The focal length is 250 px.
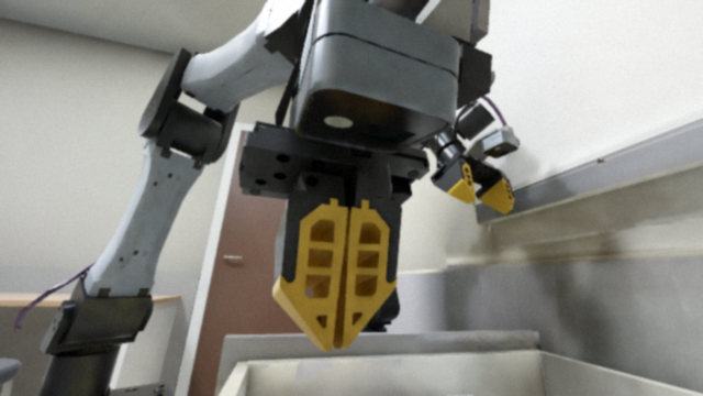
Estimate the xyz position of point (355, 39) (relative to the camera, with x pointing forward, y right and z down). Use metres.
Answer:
(0.056, 0.001, -0.036)

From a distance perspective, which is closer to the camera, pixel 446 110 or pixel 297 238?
pixel 446 110

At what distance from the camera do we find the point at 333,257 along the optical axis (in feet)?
0.352

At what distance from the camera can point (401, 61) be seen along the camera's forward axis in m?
0.059

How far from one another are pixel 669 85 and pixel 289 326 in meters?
2.001

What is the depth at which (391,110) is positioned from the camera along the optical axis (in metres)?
0.064

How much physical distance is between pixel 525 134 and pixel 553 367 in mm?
410

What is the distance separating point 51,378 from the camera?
283mm

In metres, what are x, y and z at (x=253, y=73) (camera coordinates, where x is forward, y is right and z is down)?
(0.261, -0.104, -0.132)

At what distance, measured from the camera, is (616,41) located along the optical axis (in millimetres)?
365

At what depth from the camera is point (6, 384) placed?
3.297ft

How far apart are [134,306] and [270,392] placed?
20.8cm

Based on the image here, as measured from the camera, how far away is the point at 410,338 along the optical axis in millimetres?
381

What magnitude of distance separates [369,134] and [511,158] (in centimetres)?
53.8

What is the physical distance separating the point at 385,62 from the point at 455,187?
373 millimetres

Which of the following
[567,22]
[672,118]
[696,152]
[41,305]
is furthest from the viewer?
[41,305]

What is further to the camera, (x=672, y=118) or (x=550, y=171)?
(x=550, y=171)

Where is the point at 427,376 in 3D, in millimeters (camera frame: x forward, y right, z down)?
(356, 110, 258)

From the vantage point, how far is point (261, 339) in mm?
332

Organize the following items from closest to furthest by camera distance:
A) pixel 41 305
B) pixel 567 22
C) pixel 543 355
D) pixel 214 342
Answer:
pixel 543 355
pixel 567 22
pixel 41 305
pixel 214 342

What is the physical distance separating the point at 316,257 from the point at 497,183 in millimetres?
454

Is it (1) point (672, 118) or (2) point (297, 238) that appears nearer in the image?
(2) point (297, 238)

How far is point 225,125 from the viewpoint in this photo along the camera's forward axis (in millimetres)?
365
